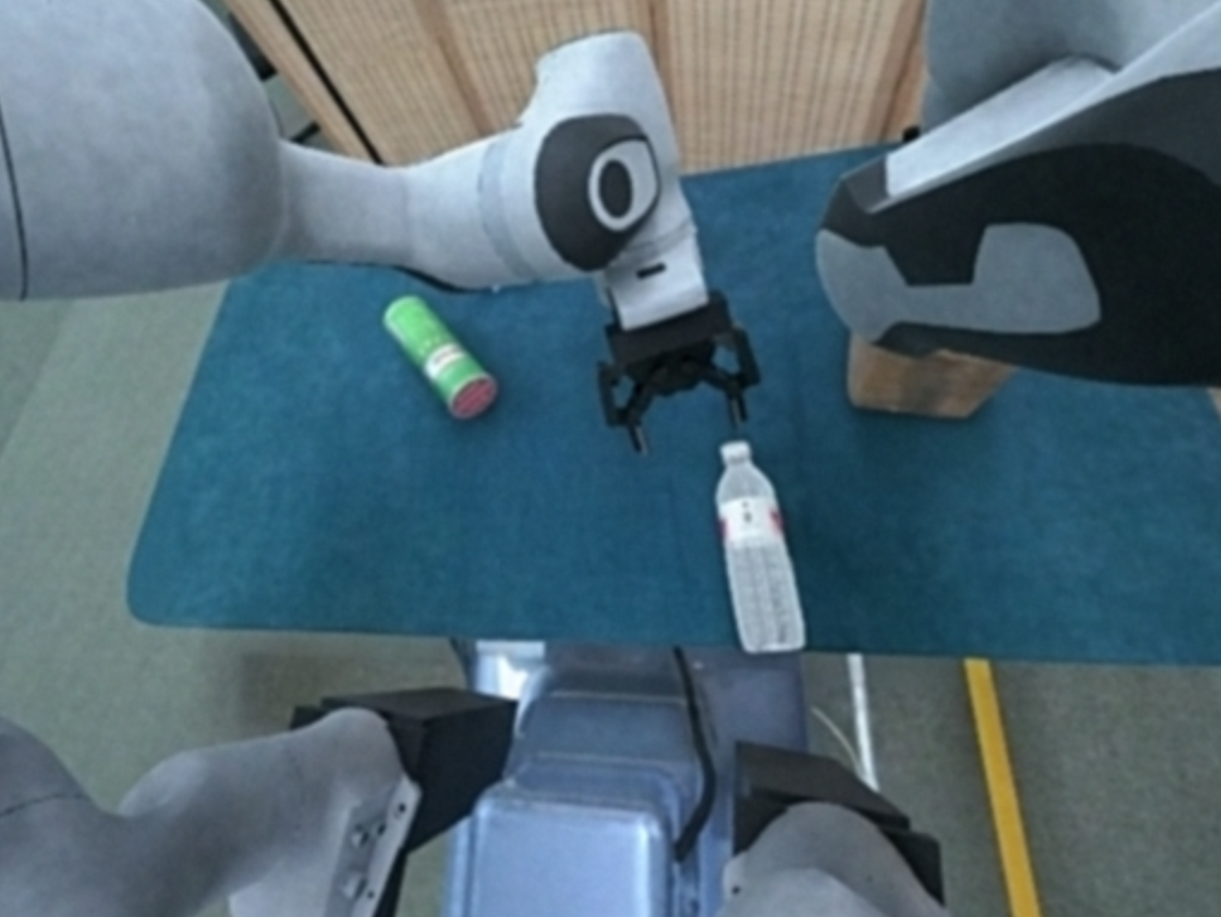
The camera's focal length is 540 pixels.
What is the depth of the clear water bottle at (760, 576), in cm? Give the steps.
True size ≈ 19.9 cm
Opposite edges: (737, 459), (775, 651)
Size in pixels = √((775 - 737)² + (651 - 459)²) = 196 px
Distance = focal length × true size / size in pixels = 540 × 19.9 / 196 = 54.8 cm
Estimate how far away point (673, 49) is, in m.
1.156
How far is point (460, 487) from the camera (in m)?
0.724
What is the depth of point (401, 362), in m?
0.829
